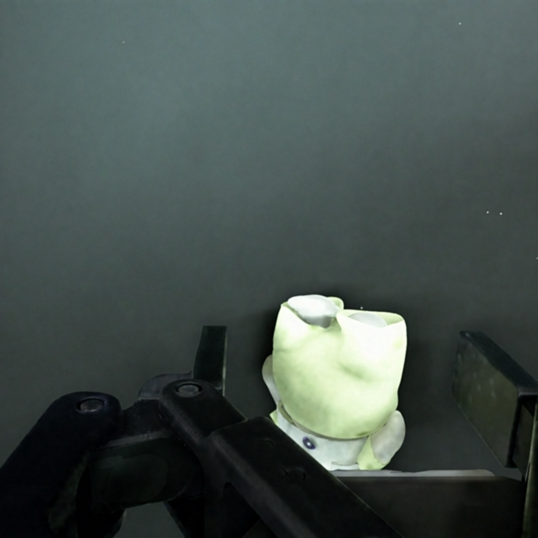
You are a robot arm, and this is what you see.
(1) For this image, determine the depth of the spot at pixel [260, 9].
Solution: 15.8 cm
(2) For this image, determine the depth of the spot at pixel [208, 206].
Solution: 17.2 cm
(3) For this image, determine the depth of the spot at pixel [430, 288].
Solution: 18.2 cm
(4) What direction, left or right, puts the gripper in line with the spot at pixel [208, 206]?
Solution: Left
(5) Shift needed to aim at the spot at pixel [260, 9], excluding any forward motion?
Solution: 2.2 cm left, then 9.7 cm up
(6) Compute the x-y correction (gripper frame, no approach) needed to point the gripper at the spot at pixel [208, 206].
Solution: 3.8 cm left, then 4.1 cm up
